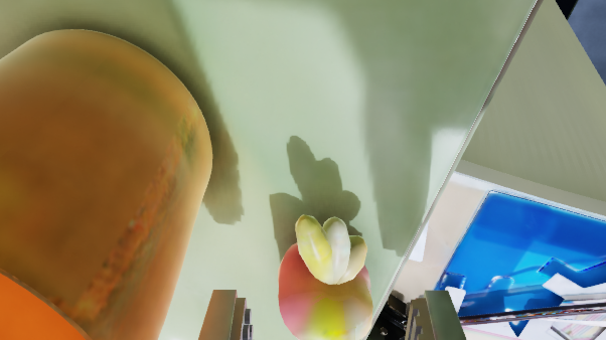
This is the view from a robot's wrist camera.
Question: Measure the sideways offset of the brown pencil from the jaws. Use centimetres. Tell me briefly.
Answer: 16.9 centimeters to the right, approximately.

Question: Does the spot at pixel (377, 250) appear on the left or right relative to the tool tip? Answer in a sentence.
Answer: That's right.

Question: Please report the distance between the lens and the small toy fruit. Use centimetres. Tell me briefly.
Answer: Somewhere near 11.7 centimeters.

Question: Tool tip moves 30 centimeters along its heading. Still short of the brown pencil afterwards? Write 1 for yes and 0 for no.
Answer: 0

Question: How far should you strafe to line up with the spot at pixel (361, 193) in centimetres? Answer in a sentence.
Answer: It comes to 0.8 centimeters to the right.

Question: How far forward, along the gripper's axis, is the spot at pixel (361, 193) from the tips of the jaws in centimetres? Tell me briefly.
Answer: Roughly 2.4 centimeters.

